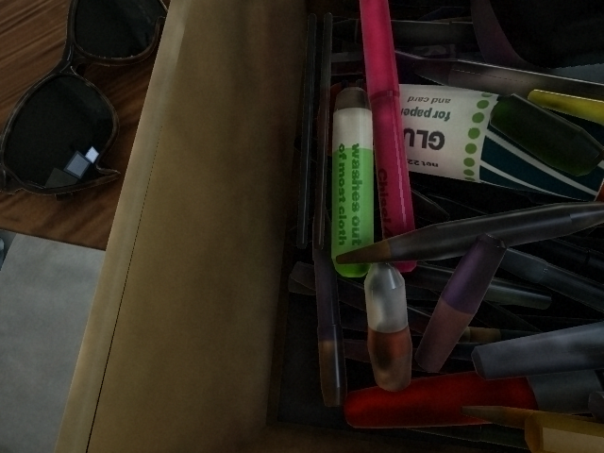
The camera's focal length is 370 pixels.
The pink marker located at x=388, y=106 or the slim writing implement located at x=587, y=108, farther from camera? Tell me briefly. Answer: I think the pink marker.
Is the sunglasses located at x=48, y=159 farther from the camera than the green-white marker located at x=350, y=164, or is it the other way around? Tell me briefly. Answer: The sunglasses sits farther back.
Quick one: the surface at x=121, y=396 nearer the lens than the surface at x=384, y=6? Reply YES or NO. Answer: YES
